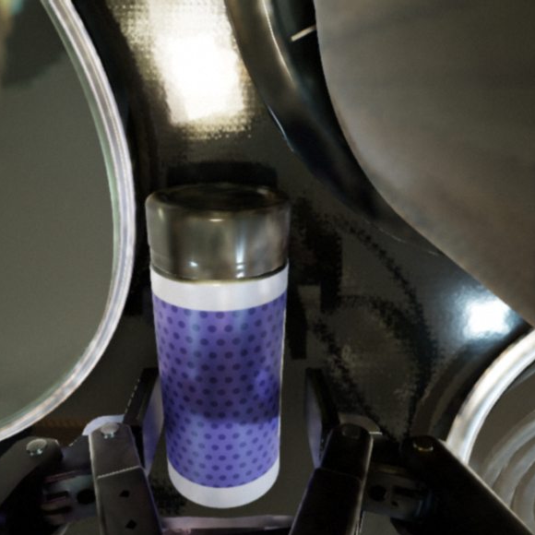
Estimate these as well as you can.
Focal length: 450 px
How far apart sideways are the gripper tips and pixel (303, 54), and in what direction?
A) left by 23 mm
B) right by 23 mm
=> B
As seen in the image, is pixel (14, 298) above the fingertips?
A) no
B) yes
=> B
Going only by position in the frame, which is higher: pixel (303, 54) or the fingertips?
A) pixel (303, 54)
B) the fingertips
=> A
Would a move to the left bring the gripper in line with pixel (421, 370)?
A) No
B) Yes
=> A
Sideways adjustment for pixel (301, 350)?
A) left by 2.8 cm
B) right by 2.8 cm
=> B
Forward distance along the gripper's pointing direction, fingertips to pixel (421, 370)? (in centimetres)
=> 1.5 cm
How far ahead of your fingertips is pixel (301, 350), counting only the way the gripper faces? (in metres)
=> 0.013 m
